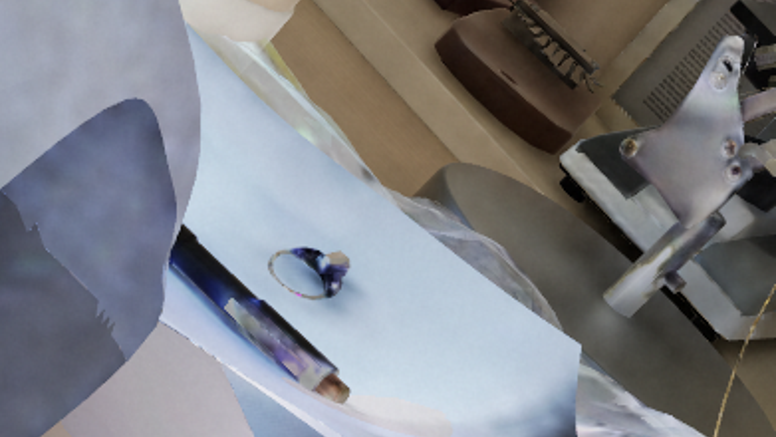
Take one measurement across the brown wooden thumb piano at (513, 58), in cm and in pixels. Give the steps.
True size: about 7.6 cm
Opposite edges: (464, 15), (585, 121)
Size in pixels = sqrt((585 - 464)^2 + (121 - 15)^2) = 161 px
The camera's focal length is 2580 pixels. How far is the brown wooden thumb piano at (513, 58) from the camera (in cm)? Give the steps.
Distance from the camera = focal length * true size / size in pixels = 2580 * 7.6 / 161 = 121.8 cm
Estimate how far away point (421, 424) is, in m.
0.731
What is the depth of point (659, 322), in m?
1.016
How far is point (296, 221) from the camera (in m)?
0.812
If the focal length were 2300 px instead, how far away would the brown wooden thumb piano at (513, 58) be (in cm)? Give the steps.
Distance from the camera = focal length * true size / size in pixels = 2300 * 7.6 / 161 = 108.6 cm
